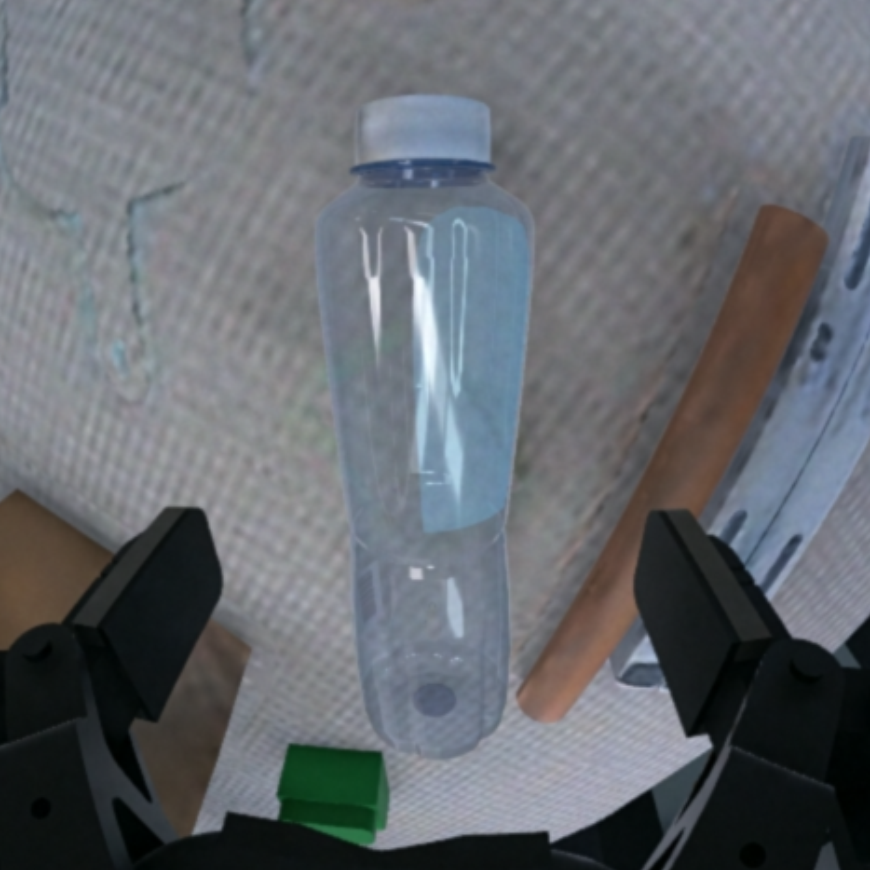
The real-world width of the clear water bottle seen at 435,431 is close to five centimetres.
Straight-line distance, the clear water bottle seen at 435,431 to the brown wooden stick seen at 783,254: thirteen centimetres.
